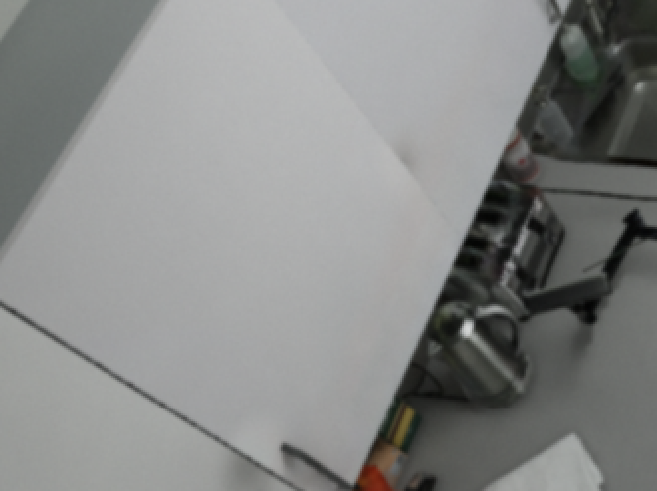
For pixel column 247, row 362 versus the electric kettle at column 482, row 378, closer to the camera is pixel column 247, row 362.
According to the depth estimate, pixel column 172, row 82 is 1.2 meters from the camera.
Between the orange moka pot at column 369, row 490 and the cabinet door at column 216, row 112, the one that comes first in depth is the cabinet door.
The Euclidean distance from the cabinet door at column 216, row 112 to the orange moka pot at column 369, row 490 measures 0.9 meters.
